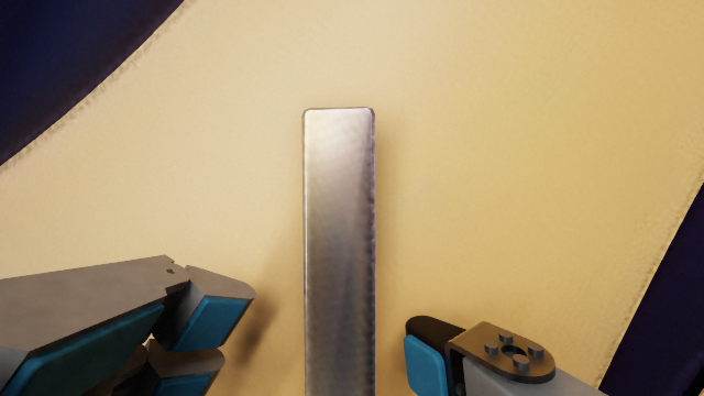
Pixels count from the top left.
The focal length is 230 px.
more distant of the metal bar weight at [332, 130] / point [516, 208] - Point [516, 208]
closest to lens, point [54, 373] or point [380, 361] - Point [54, 373]
point [132, 382] depth - 9 centimeters
straight-line distance point [471, 139] to the metal bar weight at [332, 130] - 8 centimeters
point [692, 187] distance from viewpoint - 12 centimeters
point [471, 139] depth value - 13 centimeters
sensor-to-point [674, 3] distance - 12 centimeters
measured distance point [380, 361] to point [132, 382] - 11 centimeters
